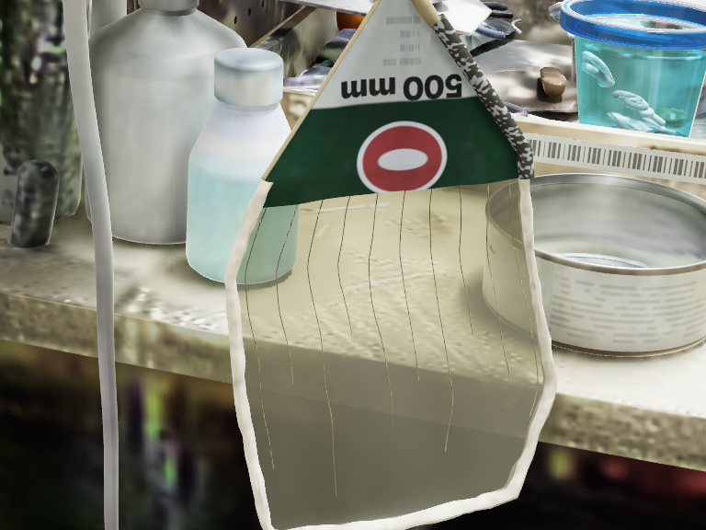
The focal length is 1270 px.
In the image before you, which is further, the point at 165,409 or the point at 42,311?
the point at 165,409

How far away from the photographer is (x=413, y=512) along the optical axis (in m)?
0.38

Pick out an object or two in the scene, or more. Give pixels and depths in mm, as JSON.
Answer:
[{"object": "hanging pentagonal packaging", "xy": [383, 412], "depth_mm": 377}, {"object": "small dark cylinder", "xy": [33, 223], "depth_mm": 471}]

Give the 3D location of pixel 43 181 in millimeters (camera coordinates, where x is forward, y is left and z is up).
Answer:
(464, 113, 30)

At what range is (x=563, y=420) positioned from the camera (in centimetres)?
40.4

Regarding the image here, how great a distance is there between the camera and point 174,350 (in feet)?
1.42

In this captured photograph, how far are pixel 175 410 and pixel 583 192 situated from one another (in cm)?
17.5

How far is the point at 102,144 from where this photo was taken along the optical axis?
47.1 centimetres

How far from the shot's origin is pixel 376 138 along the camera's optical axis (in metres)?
0.37

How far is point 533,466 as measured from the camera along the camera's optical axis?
438 millimetres

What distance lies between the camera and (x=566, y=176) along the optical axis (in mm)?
483

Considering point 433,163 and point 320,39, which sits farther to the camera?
point 320,39

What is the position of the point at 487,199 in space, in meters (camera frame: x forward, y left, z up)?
(0.389, -0.041, 0.020)

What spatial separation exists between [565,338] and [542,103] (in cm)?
23.9

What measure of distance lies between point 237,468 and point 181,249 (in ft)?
0.28

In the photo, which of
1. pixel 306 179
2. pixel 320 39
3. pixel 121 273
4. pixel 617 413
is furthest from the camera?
pixel 320 39

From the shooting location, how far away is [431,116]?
37.5 centimetres

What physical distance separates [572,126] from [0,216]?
235 millimetres
